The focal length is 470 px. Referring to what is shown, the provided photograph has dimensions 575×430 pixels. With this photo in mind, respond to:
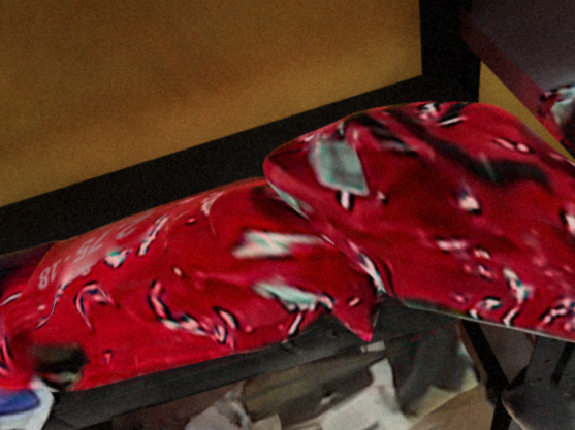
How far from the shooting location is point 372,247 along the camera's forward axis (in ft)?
1.09

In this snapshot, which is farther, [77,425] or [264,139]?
[264,139]

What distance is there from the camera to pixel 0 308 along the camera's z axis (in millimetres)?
418

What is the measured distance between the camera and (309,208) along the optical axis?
0.31 metres

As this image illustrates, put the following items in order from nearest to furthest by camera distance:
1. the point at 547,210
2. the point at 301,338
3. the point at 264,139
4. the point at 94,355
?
1. the point at 547,210
2. the point at 301,338
3. the point at 94,355
4. the point at 264,139

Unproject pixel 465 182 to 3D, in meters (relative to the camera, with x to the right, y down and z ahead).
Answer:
(0.105, -0.020, 0.275)

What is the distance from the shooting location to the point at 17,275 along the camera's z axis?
17.52 inches

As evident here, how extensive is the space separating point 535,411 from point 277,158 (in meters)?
0.46

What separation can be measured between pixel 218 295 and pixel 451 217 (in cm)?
17.9

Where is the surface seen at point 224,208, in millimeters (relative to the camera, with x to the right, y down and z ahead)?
(-41, -4, 302)

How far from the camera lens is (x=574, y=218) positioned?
28.7cm

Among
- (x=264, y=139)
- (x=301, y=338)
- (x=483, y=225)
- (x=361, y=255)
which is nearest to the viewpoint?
(x=483, y=225)

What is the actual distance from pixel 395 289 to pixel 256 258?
0.357 ft

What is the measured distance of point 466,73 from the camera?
1.773 feet

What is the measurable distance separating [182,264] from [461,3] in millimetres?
403

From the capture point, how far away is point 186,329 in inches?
14.99

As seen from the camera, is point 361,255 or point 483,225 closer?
point 483,225

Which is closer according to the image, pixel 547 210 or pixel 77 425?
pixel 547 210

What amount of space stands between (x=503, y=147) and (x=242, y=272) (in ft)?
0.64

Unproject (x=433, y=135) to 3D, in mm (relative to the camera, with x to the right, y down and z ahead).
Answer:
(83, -46, 266)

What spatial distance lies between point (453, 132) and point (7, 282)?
0.41m

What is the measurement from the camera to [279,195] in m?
0.33

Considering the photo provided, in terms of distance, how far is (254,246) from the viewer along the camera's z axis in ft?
1.07
